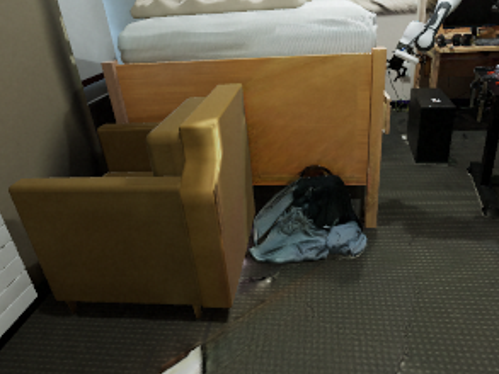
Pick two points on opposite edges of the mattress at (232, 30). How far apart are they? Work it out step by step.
True size ~ 133.6 cm
Opposite edges: (117, 36), (376, 23)
Apparent size = sqrt((376 - 117)**2 + (36 - 23)**2) = 259 px
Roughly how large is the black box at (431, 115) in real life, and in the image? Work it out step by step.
True size ~ 62.8 cm
Opposite edges: (427, 163), (434, 88)
Apparent size = sqrt((434 - 427)**2 + (163 - 88)**2) = 75 px
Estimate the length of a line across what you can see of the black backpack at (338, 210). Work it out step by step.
True size ~ 46.0 cm
Opposite edges: (300, 177), (362, 231)
Apparent size = sqrt((362 - 300)**2 + (231 - 177)**2) = 82 px
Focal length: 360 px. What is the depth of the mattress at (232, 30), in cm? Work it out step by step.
Depth = focal length * true size / apparent size = 360 * 133.6 / 259 = 185.7 cm
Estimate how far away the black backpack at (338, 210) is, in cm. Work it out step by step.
Depth = focal length * true size / apparent size = 360 * 46.0 / 82 = 202.0 cm
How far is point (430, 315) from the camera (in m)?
1.517
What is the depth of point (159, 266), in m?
1.424
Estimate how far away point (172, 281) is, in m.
1.452
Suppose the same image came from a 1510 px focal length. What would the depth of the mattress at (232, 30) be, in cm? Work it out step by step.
Depth = focal length * true size / apparent size = 1510 * 133.6 / 259 = 778.9 cm
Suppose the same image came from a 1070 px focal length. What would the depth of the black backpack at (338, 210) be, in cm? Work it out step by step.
Depth = focal length * true size / apparent size = 1070 * 46.0 / 82 = 600.2 cm
